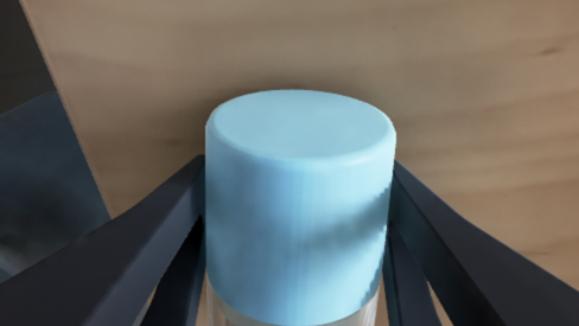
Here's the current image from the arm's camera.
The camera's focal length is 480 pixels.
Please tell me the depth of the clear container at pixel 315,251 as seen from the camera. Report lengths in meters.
Close to 0.091 meters.
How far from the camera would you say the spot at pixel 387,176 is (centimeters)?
9.5 centimeters.
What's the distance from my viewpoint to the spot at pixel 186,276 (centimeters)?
About 10.2 centimeters from the camera.
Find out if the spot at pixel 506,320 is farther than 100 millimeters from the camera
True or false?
False.
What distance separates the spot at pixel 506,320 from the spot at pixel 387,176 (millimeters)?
Around 43 millimeters, point to point.
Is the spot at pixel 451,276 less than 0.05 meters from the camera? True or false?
False.
